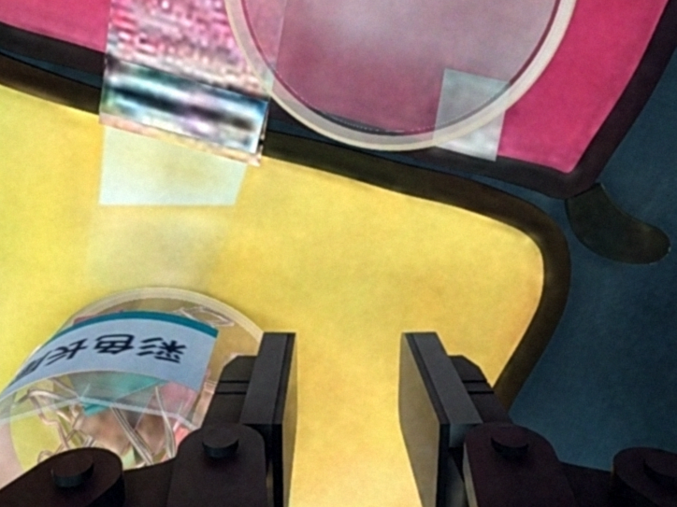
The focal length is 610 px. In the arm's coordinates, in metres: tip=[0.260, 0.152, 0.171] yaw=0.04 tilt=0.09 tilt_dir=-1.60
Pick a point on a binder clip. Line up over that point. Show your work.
Binder clip: pixel (147, 458)
Spot straight below the gripper: (339, 241)
Gap right in the picture ≈ -0.060 m
Gap up in the picture ≈ -0.061 m
Picture right, in the arm's axes = (cos(yaw), sin(yaw)) = (cos(0.04), sin(0.04)) = (0.999, 0.040)
Picture up, in the arm's axes = (-sin(yaw), cos(yaw)) = (-0.040, 0.999)
Move = gap right · picture right + gap up · picture up = -0.060 · (0.999, 0.040) + (-0.061) · (-0.040, 0.999) = (-0.058, -0.063) m
New position = tip + move = (0.260, 0.152) + (-0.058, -0.063) = (0.202, 0.089) m
Length of the move = √((-0.058)² + (-0.063)²) = 0.086 m
Already lined up (within 0.02 m)? 0.086 ≥ 0.02, so no
